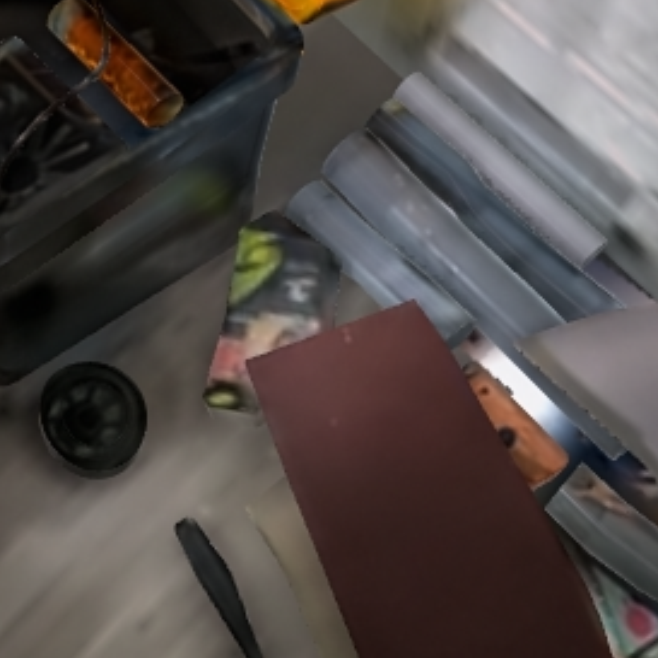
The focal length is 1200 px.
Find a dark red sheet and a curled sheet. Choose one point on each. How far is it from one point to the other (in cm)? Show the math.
Dark red sheet: pixel (362, 398), depth ≈ 57.1 cm
Curled sheet: pixel (635, 348), depth ≈ 57.1 cm
Gap in the image plane ≈ 13.2 cm
Depth gap = 57.1 − 57.1 = 0.0 cm
Total distance = √(gap in the image plane² + depth gap²) = √(13.2² + 0.0²) = 13.2 cm
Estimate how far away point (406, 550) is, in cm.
55.1
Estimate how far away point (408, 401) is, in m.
0.57
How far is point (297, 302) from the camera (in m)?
0.60
